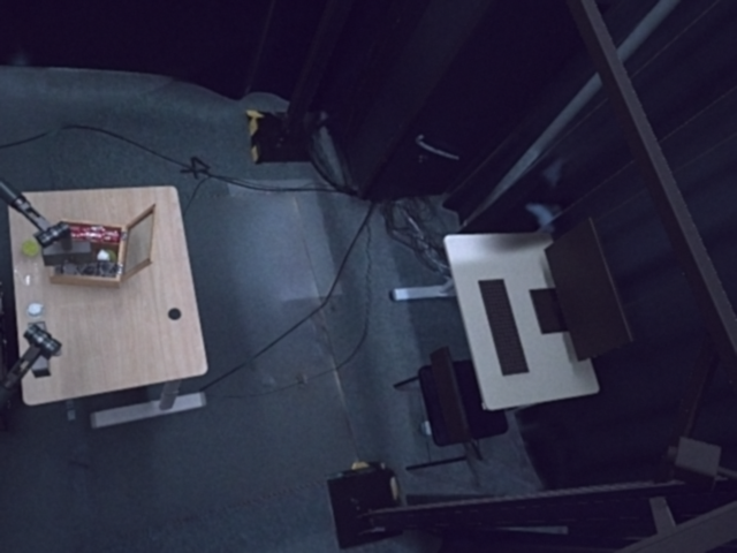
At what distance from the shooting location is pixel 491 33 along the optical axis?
236.3 centimetres

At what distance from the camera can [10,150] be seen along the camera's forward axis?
2.921 metres

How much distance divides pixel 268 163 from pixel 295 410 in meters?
1.423

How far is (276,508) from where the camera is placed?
2.725m

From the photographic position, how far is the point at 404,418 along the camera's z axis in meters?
3.117

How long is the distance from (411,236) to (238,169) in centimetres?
107.7

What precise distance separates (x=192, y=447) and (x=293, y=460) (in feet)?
1.549

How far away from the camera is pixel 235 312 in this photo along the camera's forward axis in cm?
301.0

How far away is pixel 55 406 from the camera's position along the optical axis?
256.6cm

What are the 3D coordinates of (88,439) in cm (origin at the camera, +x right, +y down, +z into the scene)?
(-121.8, 70.8, 256.1)

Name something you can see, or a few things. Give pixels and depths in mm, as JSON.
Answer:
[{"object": "light wooden tea box", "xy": [130, 243], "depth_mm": 2150}]

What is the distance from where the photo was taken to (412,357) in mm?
3271

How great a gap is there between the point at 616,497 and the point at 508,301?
4.379 ft

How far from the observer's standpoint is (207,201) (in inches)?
125.72

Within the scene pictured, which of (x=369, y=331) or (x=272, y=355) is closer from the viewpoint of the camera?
(x=272, y=355)

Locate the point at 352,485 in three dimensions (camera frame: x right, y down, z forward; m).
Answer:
(-0.076, 1.019, 2.874)

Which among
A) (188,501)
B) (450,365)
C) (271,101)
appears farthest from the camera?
(271,101)

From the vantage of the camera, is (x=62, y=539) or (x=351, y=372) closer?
(x=62, y=539)
